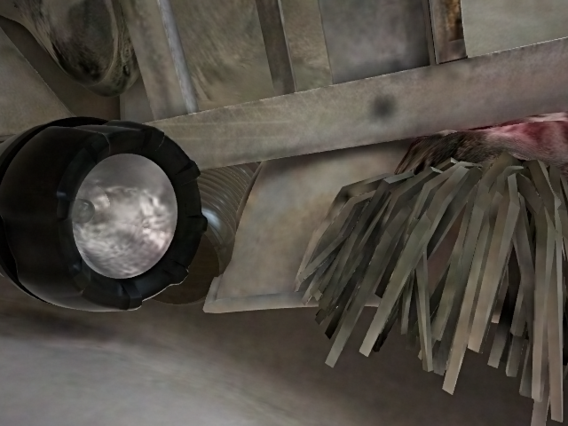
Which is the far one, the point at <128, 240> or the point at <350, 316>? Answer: the point at <128, 240>
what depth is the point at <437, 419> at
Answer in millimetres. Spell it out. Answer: one hundred seventy-one millimetres
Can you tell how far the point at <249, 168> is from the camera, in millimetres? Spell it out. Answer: two hundred ninety-three millimetres
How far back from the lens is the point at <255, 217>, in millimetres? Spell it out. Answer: two hundred three millimetres
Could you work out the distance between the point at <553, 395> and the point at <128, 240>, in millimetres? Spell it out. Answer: one hundred forty-six millimetres
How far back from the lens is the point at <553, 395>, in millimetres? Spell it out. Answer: ninety-two millimetres
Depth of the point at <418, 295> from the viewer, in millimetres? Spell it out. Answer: one hundred ten millimetres
